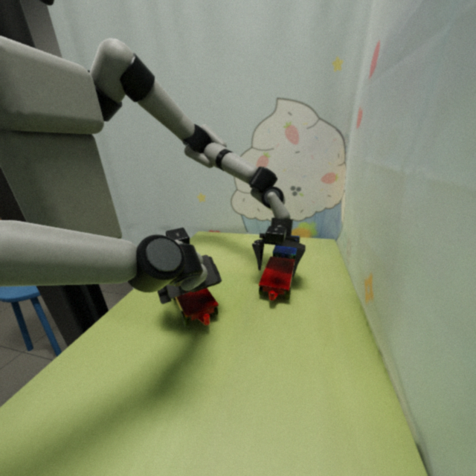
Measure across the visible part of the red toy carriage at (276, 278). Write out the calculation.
Actual span ≈ 7.6 cm
Opposite edges: (261, 276), (291, 281)
Span in the image = √((291 - 261)² + (281 - 276)²) = 30 px
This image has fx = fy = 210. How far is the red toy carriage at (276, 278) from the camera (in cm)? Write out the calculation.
Depth = focal length × actual span / span in the image = 210 × 7.6 / 30 = 53.2 cm
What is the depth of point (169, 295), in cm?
40.6
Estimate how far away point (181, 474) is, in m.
0.253
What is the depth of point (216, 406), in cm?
31.8
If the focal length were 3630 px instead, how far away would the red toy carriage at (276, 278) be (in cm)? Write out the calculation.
Depth = focal length × actual span / span in the image = 3630 × 7.6 / 30 = 919.6 cm
